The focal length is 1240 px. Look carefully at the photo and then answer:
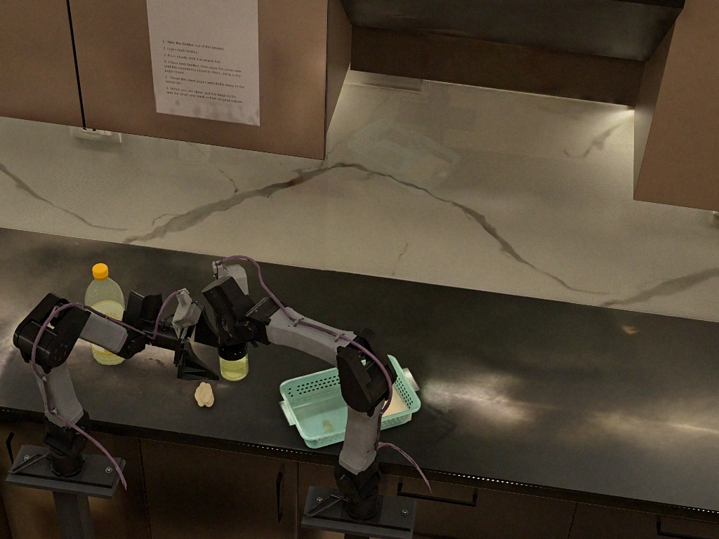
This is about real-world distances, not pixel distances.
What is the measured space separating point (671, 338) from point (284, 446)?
97.4cm

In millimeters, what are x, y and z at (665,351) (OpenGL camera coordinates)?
(721, -192, -2920)

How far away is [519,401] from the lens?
2784 mm

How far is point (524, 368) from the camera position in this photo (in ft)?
9.392

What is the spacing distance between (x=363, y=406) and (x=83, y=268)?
1086mm

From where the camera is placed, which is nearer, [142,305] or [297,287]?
[142,305]

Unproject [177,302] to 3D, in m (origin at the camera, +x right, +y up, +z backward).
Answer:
(-0.438, -0.080, -2.981)

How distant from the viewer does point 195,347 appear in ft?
9.429

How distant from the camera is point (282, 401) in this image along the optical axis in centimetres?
276.0

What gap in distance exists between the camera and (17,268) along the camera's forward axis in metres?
3.051

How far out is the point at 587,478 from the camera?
2628mm

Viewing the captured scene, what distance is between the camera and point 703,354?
9.568 ft

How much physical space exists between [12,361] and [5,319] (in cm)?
14.0

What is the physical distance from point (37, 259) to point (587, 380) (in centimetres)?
137.0

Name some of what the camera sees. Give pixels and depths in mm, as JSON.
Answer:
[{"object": "small yellow-green bottle", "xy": [235, 373], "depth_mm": 2647}, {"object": "mint-green plastic basket", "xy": [316, 406], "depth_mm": 2748}]

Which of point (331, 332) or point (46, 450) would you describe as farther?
point (46, 450)

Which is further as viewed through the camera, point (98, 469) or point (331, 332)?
point (98, 469)

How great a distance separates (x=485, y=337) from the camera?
115.47 inches
